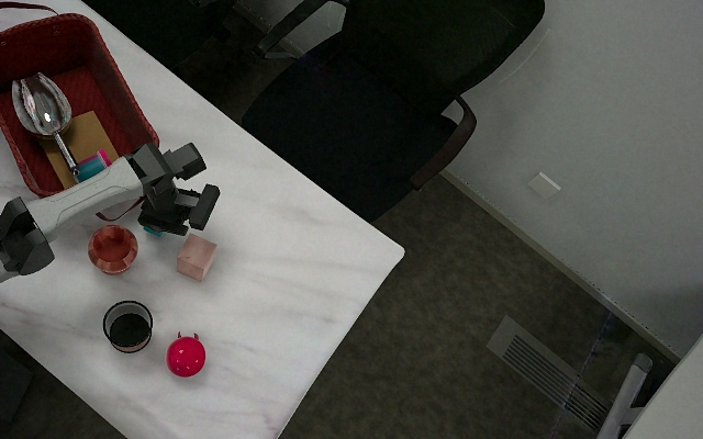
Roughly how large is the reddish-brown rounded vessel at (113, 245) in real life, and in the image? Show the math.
Real span: about 9.6 cm
Edge pixels: (101, 271), (123, 227)
Span in pixels = sqrt((123 - 101)^2 + (271 - 227)^2) = 49 px
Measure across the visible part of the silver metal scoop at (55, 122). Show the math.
Real span: about 9.3 cm
Edge pixels: (32, 134), (72, 114)
Span in pixels = sqrt((72 - 32)^2 + (134 - 114)^2) = 45 px
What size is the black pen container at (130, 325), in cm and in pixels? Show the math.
Real span: about 9.6 cm
Edge pixels: (103, 327), (152, 327)
Span in pixels = 152 - 103 = 49 px
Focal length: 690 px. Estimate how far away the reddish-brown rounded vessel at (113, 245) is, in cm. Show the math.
Distance from the camera = focal length * real span / span in pixels = 690 * 9.6 / 49 = 135.2 cm
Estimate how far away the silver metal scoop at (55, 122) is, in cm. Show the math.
Distance from the camera = focal length * real span / span in pixels = 690 * 9.3 / 45 = 142.6 cm
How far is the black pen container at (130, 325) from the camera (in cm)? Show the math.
Distance from the camera = focal length * real span / span in pixels = 690 * 9.6 / 49 = 135.2 cm
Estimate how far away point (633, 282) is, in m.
2.361
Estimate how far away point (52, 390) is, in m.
1.999
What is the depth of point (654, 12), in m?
1.576
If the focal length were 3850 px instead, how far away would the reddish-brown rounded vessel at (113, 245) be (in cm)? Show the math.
Distance from the camera = focal length * real span / span in pixels = 3850 * 9.6 / 49 = 754.3 cm
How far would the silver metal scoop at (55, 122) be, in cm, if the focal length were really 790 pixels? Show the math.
Distance from the camera = focal length * real span / span in pixels = 790 * 9.3 / 45 = 163.3 cm
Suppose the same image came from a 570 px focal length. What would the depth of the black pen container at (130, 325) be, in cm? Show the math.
Distance from the camera = focal length * real span / span in pixels = 570 * 9.6 / 49 = 111.7 cm
